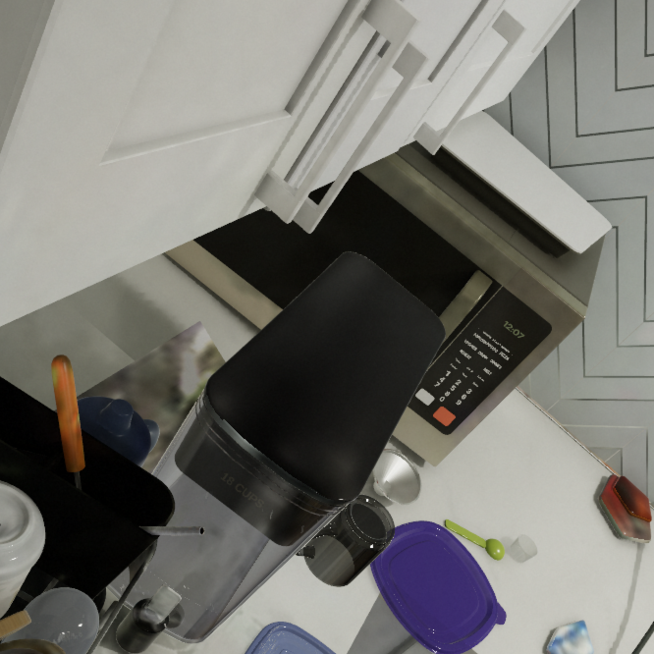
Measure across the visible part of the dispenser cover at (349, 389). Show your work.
Actual size: about 14.3 cm
Endpoints: (269, 323), (395, 427)
Size in the image = sqrt((395 - 269)^2 + (427 - 323)^2) = 163 px
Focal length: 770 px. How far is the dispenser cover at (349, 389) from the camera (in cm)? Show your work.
Distance from the camera = focal length * actual size / size in the image = 770 * 14.3 / 163 = 67.6 cm
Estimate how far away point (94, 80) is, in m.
0.266
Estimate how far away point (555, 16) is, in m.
1.092
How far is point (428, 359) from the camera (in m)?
0.793
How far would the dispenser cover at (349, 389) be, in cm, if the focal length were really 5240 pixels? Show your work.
Distance from the camera = focal length * actual size / size in the image = 5240 * 14.3 / 163 = 459.7 cm
